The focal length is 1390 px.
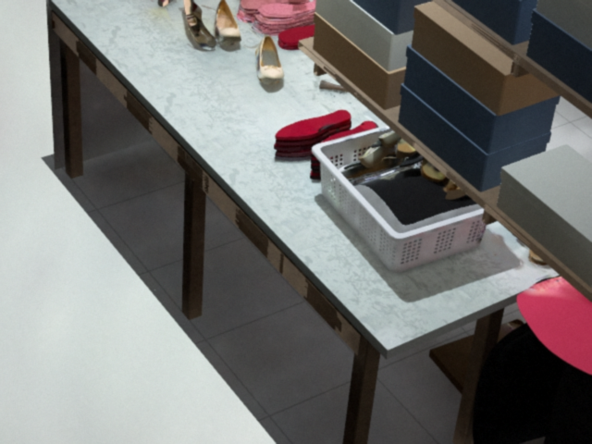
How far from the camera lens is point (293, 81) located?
4.289 m

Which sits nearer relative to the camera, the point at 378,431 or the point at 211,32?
the point at 378,431

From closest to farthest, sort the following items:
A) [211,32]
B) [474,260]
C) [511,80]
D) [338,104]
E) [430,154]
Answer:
1. [511,80]
2. [430,154]
3. [474,260]
4. [338,104]
5. [211,32]

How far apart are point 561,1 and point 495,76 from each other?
261 millimetres

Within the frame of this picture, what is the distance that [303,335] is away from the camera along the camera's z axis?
443.5cm

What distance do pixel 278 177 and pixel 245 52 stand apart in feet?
2.158

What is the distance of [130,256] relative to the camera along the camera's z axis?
184.15 inches

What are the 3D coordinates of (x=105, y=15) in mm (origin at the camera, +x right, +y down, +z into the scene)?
(-617, -671, 4522)

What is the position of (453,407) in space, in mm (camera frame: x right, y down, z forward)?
(479, 563, 4231)

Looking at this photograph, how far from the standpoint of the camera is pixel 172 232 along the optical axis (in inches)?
188.66

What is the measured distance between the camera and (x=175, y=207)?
4901mm

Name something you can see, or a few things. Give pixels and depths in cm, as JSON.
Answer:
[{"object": "pointed flat shoe", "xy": [225, 22], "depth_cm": 451.3}, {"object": "white plastic basket", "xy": [462, 228], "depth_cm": 362.9}]

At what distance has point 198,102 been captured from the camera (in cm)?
416.7

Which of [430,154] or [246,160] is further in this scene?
[246,160]

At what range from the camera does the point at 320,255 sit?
3647 mm

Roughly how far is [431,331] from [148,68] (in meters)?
1.372

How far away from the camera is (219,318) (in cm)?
446.9

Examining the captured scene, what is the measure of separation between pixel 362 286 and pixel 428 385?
0.844m
